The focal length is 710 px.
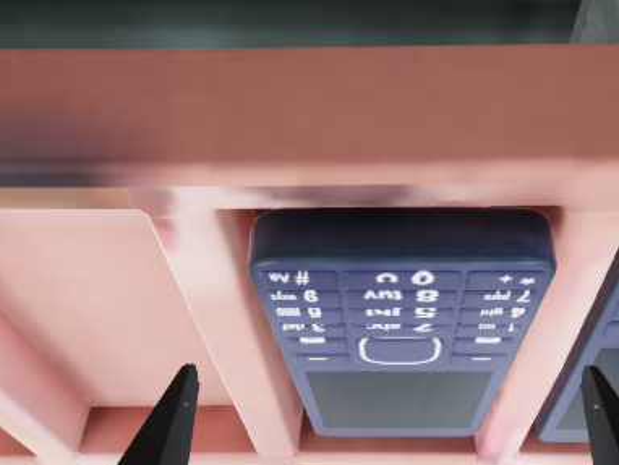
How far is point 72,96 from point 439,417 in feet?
0.45

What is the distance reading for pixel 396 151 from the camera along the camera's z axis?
0.12 metres

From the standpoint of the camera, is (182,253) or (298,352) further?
(298,352)

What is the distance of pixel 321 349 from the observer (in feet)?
0.52

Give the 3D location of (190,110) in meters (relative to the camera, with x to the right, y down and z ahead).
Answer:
(-0.020, -0.021, 0.129)

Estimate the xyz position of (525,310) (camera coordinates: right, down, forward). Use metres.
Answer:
(0.042, 0.015, 0.135)

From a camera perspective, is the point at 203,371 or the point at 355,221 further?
the point at 203,371

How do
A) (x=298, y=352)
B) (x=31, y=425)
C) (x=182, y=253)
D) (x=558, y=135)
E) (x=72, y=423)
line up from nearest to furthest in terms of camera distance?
1. (x=558, y=135)
2. (x=182, y=253)
3. (x=298, y=352)
4. (x=31, y=425)
5. (x=72, y=423)

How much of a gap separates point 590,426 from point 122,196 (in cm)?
9.2

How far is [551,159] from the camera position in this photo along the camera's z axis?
0.12 m

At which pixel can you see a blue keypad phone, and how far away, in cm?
(443,290), 12.9 cm

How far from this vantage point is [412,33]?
1.04 meters

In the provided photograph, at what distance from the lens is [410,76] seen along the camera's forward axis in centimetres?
13.0

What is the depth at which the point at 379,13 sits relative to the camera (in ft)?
3.36

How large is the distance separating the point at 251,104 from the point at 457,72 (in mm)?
37

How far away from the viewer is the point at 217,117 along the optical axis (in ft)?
0.42

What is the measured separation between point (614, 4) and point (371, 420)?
22.23 inches

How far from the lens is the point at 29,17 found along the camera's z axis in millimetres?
1083
